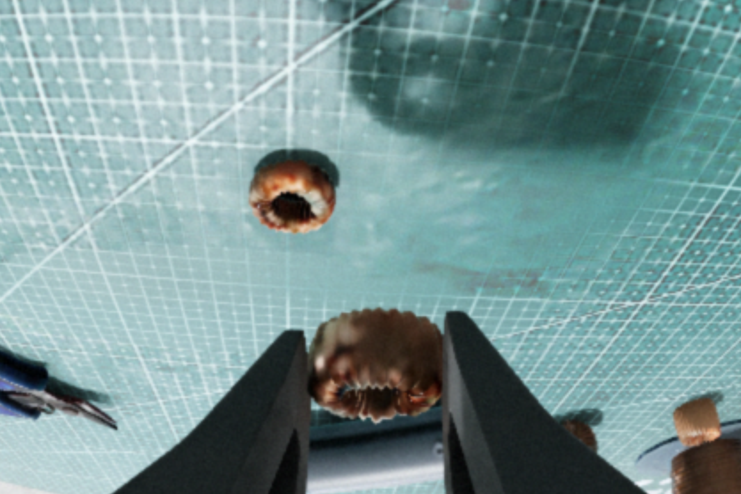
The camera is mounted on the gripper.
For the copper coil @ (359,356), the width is 2.0 centimetres.
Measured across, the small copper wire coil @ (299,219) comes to 1.7 centimetres.
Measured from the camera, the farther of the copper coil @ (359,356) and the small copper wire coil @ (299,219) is the small copper wire coil.
